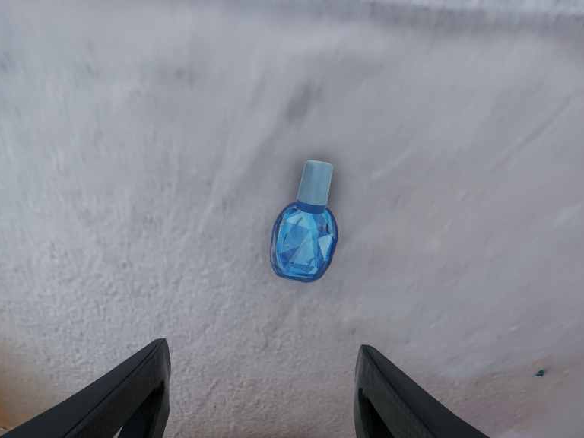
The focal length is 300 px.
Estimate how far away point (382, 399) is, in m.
0.072
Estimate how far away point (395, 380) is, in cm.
7.2
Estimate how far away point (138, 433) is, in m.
0.080
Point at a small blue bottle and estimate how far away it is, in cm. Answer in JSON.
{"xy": [309, 247], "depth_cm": 13.8}
